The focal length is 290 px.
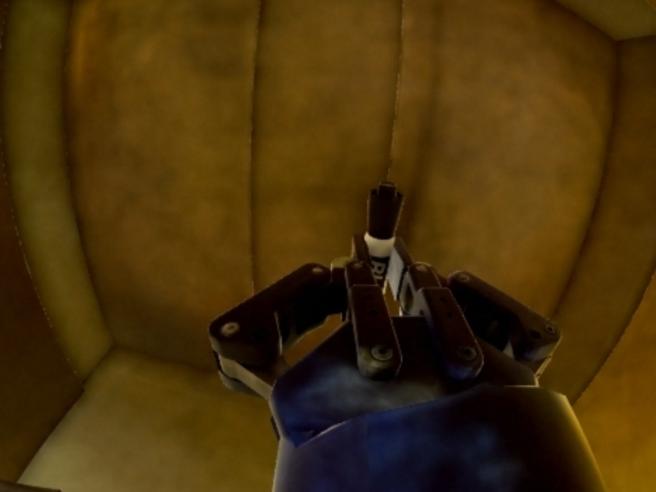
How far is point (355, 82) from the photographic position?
0.151m

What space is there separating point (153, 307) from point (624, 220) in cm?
39.2

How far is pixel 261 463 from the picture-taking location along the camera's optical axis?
16.9cm

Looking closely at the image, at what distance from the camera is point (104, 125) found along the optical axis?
157 mm

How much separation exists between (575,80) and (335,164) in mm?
192

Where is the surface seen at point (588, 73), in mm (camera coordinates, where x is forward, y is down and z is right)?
(124, -126, 195)

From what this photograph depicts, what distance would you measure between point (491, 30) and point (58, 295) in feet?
1.247

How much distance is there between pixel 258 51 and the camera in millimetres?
144

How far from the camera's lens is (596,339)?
15.0 cm

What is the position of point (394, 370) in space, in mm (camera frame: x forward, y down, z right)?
(69, 32, 17)

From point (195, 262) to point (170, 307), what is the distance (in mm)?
58

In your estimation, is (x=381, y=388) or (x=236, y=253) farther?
(x=236, y=253)

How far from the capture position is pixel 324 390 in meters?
0.067

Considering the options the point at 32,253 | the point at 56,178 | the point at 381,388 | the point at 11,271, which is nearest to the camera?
the point at 381,388

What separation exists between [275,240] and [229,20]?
0.492ft

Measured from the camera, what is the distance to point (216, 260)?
19.8 cm

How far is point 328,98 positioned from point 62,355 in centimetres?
29.2

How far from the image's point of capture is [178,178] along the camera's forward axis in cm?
17.4

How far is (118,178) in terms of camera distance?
0.571 feet

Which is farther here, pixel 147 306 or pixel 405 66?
pixel 147 306

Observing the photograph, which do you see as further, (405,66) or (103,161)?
(103,161)

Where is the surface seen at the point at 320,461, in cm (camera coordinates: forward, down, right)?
(3.9, 3.6, -0.1)

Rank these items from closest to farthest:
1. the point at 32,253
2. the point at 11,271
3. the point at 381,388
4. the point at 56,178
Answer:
the point at 381,388 → the point at 11,271 → the point at 32,253 → the point at 56,178
